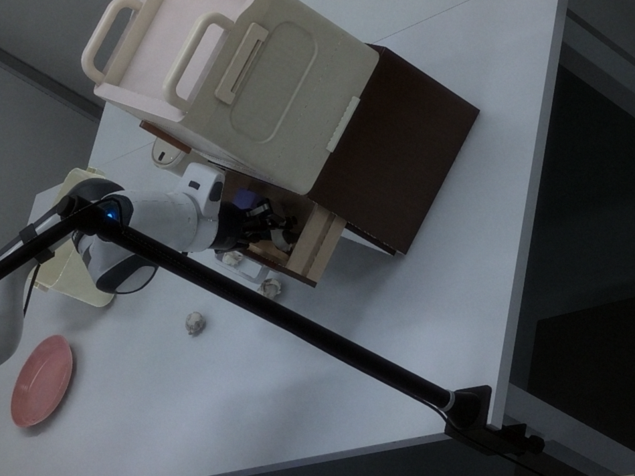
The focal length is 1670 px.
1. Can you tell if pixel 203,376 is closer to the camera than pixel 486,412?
No.
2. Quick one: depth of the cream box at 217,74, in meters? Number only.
2.41
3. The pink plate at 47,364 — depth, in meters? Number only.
3.41
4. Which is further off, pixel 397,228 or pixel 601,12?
pixel 601,12
